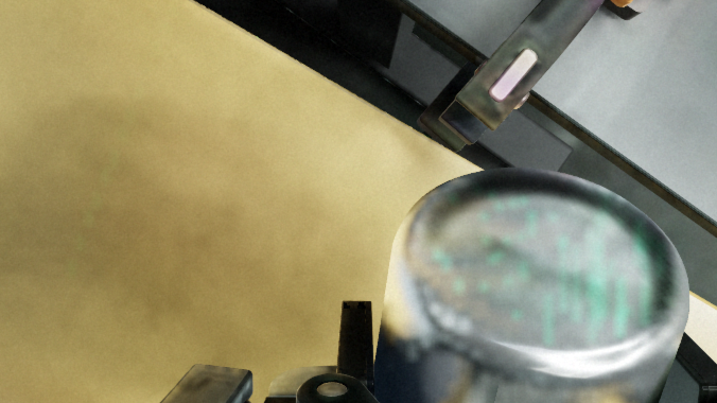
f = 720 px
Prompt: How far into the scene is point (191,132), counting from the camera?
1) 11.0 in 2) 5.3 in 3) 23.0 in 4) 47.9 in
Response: 1) 11.0 in

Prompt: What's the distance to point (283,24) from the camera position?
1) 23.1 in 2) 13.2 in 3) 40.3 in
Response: 3) 40.3 in

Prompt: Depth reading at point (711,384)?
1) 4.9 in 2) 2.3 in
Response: 1) 4.9 in

